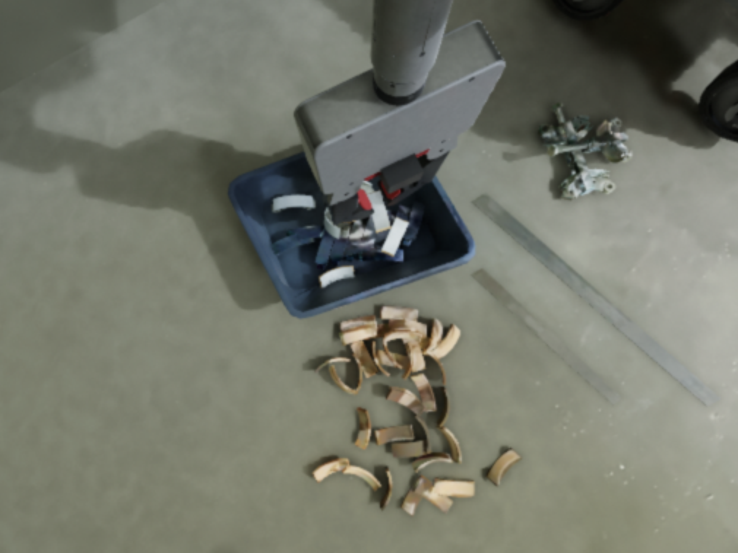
Query: What's the distance from my viewpoint to the long flat metal strip at (659, 355)?
Result: 0.71 meters.
Query: Of the spot at pixel (428, 143) and the spot at pixel (731, 92), is the latter farther from the camera? Yes or no?
Result: Yes.
Query: i need the depth for the spot at pixel (319, 99)
Result: 0.32 meters.
Query: Give the depth of the thin flat bar at (490, 283) relative to the camera.
Result: 0.71 meters.
Query: Nearer to camera: the spot at pixel (406, 143), or the spot at pixel (335, 374)?
Result: The spot at pixel (406, 143).
Query: Find the distance between the spot at pixel (428, 143) and the thin flat bar at (490, 283).
Result: 0.35 meters.
